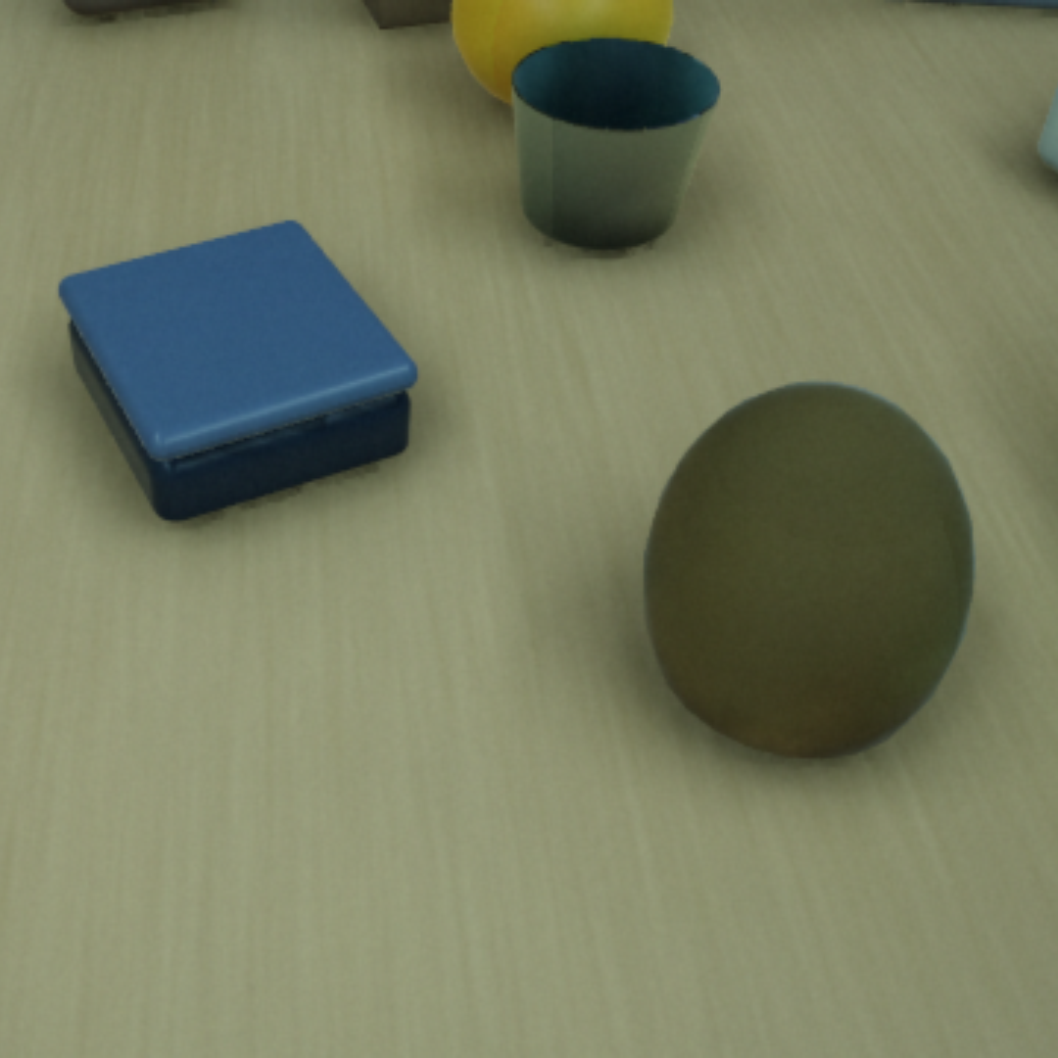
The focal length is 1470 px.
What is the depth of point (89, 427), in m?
0.314
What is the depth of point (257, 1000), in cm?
21.7
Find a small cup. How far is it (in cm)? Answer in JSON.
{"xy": [589, 139], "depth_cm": 33.1}
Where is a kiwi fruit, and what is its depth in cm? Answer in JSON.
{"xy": [783, 559], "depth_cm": 22.1}
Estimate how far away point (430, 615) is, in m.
0.272
